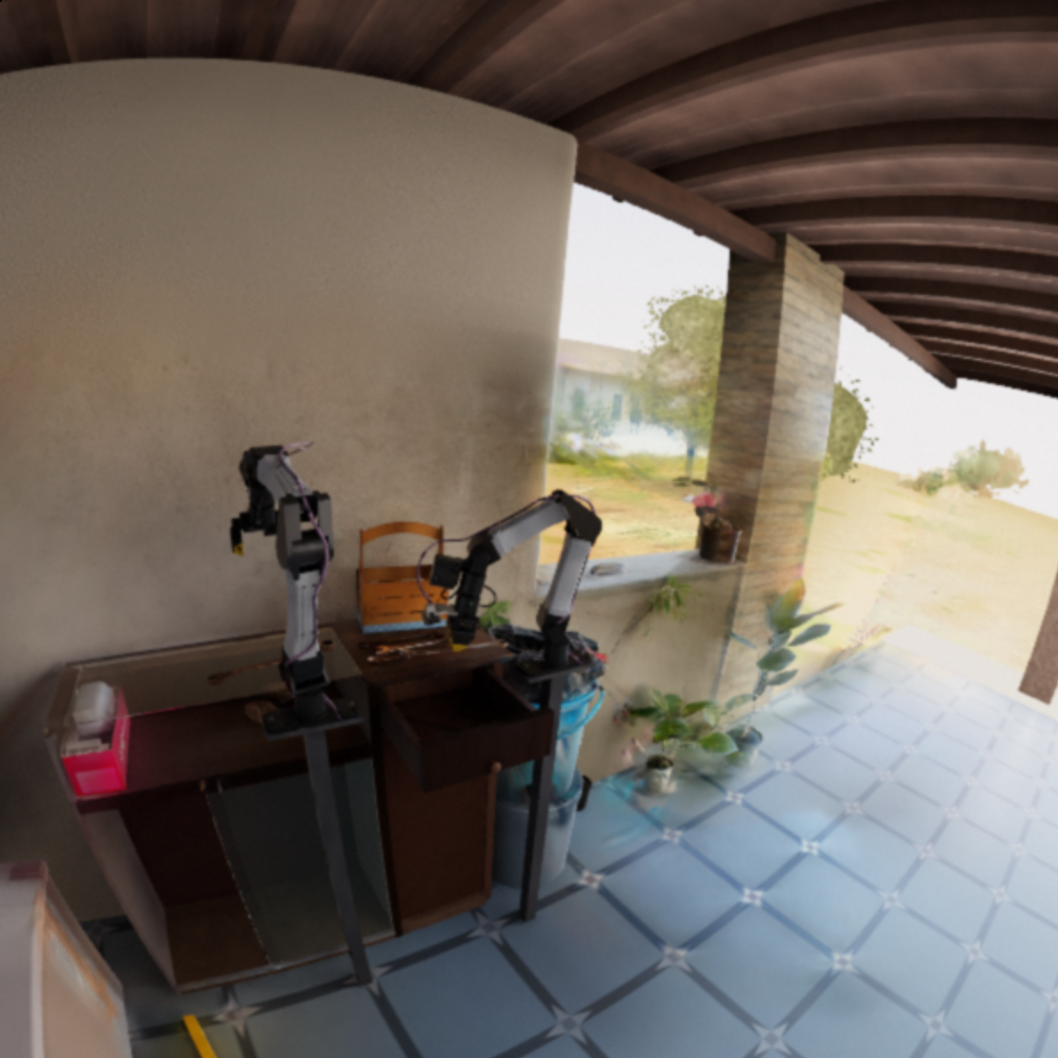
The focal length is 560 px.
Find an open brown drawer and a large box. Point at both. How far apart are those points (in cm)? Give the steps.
Open brown drawer: pixel (437, 760), depth ≈ 111.3 cm
Large box: pixel (25, 947), depth ≈ 67.4 cm
Gap in the image plane ≈ 104.1 cm
Depth gap = 111.3 - 67.4 = 43.9 cm
Distance = √(gap in the image plane² + depth gap²) = √(104.1² + 43.9²) = 113.0 cm
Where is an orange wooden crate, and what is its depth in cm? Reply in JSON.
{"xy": [394, 593], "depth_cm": 148.1}
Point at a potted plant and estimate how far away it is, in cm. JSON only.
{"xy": [677, 728], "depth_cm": 228.2}
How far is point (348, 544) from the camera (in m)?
1.526
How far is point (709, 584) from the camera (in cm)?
255.6
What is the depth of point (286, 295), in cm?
118.1
